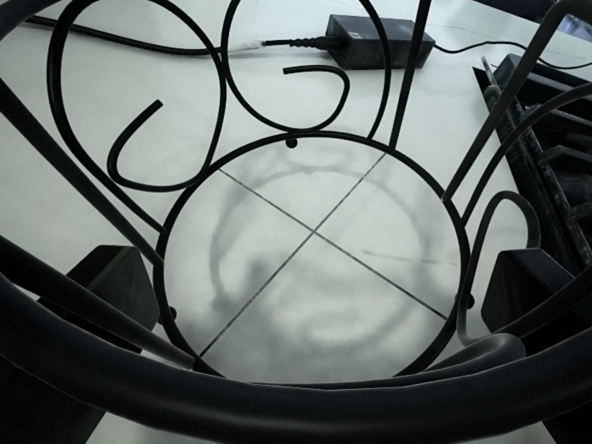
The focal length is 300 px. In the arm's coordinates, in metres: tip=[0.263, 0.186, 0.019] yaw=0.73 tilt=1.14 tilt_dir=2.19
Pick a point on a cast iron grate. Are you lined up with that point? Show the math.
Cast iron grate: pixel (547, 162)
Spot straight below the gripper: (279, 330)
Offset right in the picture ≈ 0.208 m
Offset up in the picture ≈ 0.141 m
Picture right, in the arm's axes = (cos(yaw), sin(yaw)) = (cos(0.73), sin(0.73)) = (0.745, 0.667)
Picture up, in the arm's axes = (-sin(yaw), cos(yaw)) = (-0.667, 0.745)
Move = offset right · picture right + offset up · picture up = 0.208 · (0.745, 0.667) + 0.141 · (-0.667, 0.745) = (0.061, 0.244) m
New position = tip + move = (0.263, 0.186) + (0.061, 0.244) = (0.324, 0.430) m
Distance to move = √(0.061² + 0.244²) = 0.252 m
Lined up (within 0.02 m)? 0.252 ≥ 0.02, so no
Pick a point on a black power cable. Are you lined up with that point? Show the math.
Black power cable: pixel (156, 47)
Spot straight below the gripper: (279, 330)
Offset right in the picture ≈ -0.116 m
Offset up in the picture ≈ 0.205 m
Picture right, in the arm's axes = (cos(yaw), sin(yaw)) = (cos(0.73), sin(0.73)) = (0.745, 0.667)
Picture up, in the arm's axes = (-sin(yaw), cos(yaw)) = (-0.667, 0.745)
Move = offset right · picture right + offset up · picture up = -0.116 · (0.745, 0.667) + 0.205 · (-0.667, 0.745) = (-0.223, 0.075) m
New position = tip + move = (0.263, 0.186) + (-0.223, 0.075) = (0.040, 0.261) m
Distance to move = √((-0.223)² + 0.075²) = 0.235 m
Lined up (within 0.02 m)? 0.235 ≥ 0.02, so no
